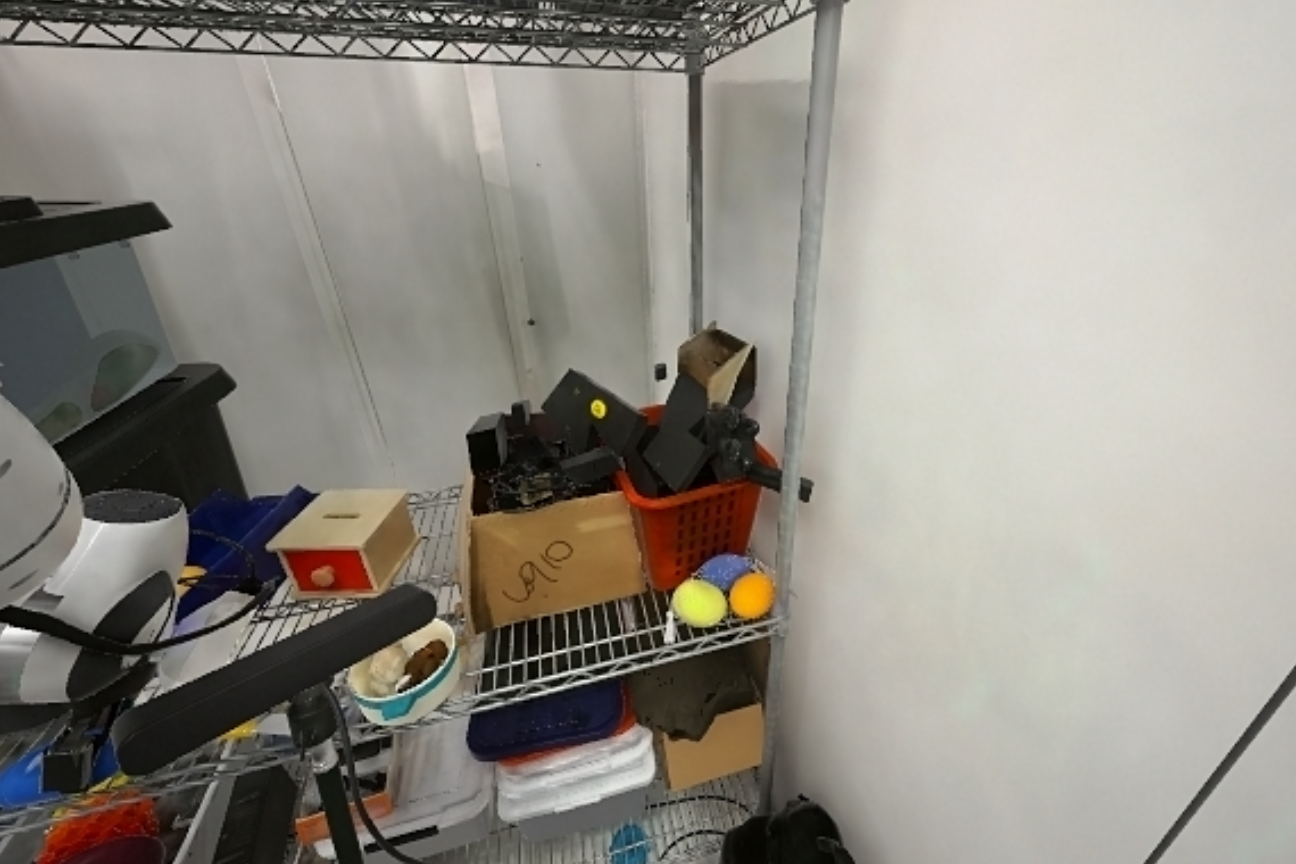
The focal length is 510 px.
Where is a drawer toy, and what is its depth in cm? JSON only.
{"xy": [330, 544], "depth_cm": 79.4}
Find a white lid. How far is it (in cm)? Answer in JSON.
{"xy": [546, 760], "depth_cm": 98.9}
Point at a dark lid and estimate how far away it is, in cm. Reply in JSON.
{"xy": [76, 228], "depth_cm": 67.4}
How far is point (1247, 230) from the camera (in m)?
0.278
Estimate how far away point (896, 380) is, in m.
0.570
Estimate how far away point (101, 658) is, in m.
0.419
